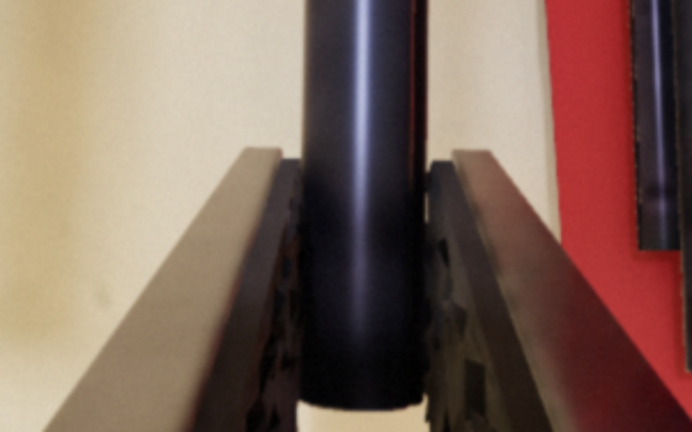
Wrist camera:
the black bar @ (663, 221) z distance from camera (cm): 22.3
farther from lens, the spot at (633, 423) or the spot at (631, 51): spot at (631, 51)
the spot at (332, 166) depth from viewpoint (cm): 8.1
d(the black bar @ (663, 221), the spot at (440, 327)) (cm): 16.7
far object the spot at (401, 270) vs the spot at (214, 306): spot at (401, 270)
